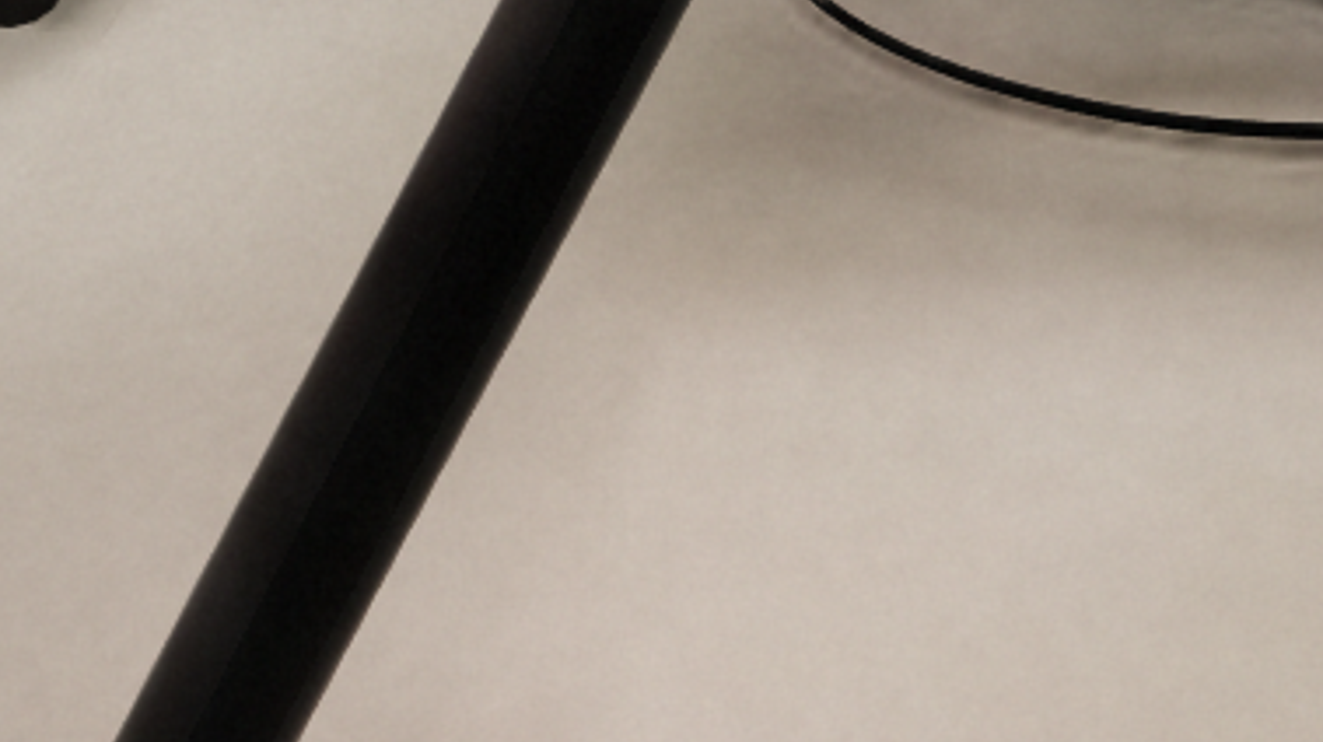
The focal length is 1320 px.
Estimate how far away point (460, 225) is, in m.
0.10
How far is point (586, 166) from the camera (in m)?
0.10
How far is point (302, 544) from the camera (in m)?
0.10
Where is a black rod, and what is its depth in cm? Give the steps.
Pixel: (327, 516)
Edge pixels: (287, 409), (433, 486)
Size in the image = sqrt((433 - 287)^2 + (486 - 409)^2) = 165 px
Real size ≈ 1.3 cm
Distance = focal length * real size / size in the image = 1320 * 1.3 / 165 = 10.4 cm
